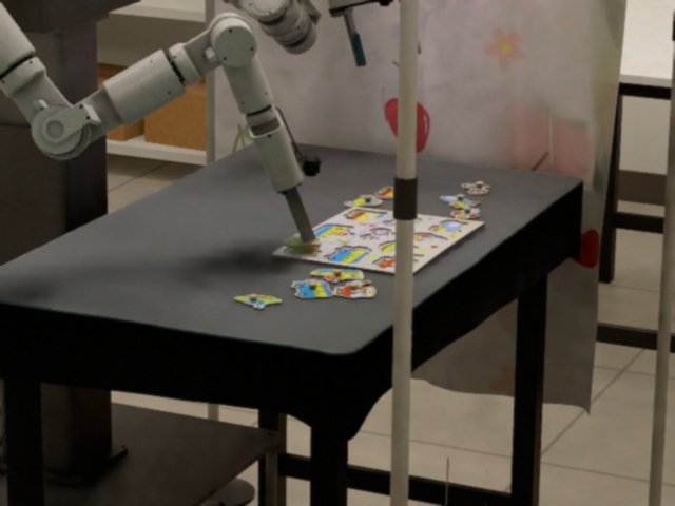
Which has the larger depth value, the surface at <248, 177> or the surface at <354, 319>? Return JSON.
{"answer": "surface at <248, 177>"}
camera to the surface at <267, 121> distance pls
Use meters. Return JSON.
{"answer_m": 3.19}
camera to the surface at <333, 8> distance pls
Use meters. Return JSON.
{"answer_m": 3.72}
How far apart are the surface at <280, 375> and the surface at <333, 8> in real space, point to point (meters)? Return JSON.
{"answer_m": 0.99}
Which is closer to where the photo was taken from, the surface at <513, 246> or the surface at <280, 375>? Return JSON.
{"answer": "surface at <280, 375>"}
Depth to the surface at <349, 296>, please. Use meters. Return JSON.
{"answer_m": 3.08}
Give an estimate of the distance between the surface at <513, 246> and the surface at <267, 121>. Use meters. Return JSON.
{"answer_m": 0.46}
